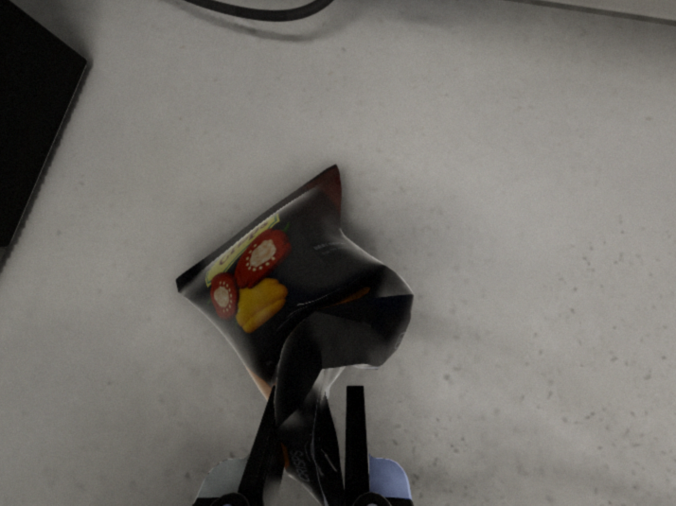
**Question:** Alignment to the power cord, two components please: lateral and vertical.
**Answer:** 1.9 centimetres left, 18.8 centimetres up

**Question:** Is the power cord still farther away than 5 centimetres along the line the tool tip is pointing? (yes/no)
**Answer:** yes

